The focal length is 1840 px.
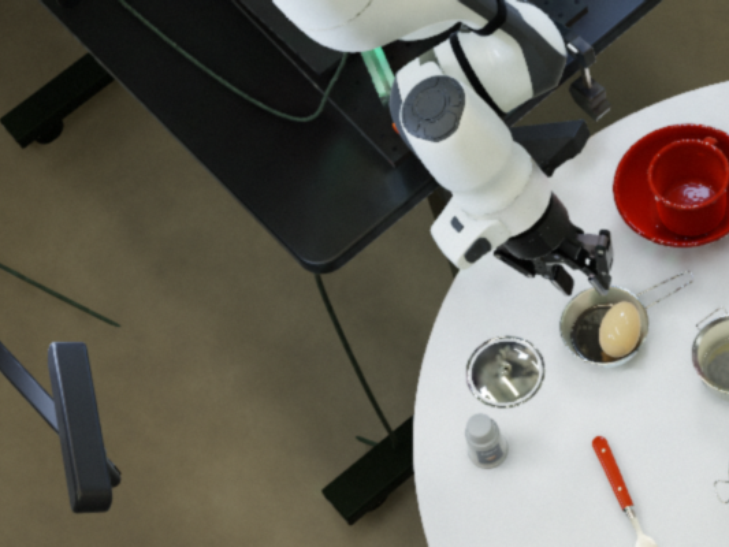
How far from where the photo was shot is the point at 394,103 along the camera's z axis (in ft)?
6.156

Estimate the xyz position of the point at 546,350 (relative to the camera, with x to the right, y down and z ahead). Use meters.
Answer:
(0.208, 0.088, 2.105)

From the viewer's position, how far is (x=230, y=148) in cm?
218.7

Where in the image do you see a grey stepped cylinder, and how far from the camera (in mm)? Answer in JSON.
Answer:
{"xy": [494, 453], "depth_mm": 2024}

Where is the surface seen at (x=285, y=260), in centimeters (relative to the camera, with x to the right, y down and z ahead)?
(-13.3, -2.2, 307.5)

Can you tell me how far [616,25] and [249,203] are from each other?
1.567 feet

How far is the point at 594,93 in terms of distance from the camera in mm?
2163

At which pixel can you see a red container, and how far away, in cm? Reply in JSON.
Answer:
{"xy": [695, 205], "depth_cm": 205.9}

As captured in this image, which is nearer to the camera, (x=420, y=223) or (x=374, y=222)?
(x=374, y=222)

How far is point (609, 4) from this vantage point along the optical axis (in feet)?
7.143

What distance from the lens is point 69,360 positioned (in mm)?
1671

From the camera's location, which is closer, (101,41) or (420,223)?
(101,41)

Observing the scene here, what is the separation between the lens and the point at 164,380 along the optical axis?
301.1 cm

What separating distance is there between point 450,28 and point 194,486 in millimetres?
1025

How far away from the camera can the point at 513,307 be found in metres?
2.141

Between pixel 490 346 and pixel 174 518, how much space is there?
0.939m

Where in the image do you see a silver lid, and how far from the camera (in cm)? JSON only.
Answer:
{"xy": [494, 367], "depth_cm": 210.0}

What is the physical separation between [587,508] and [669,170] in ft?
1.354

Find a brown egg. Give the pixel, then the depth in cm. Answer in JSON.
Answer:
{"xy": [617, 328], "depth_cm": 204.9}

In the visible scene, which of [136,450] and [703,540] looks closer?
[703,540]

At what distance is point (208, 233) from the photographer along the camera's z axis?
313.0cm

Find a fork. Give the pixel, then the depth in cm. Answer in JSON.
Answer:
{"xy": [603, 450], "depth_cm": 202.3}
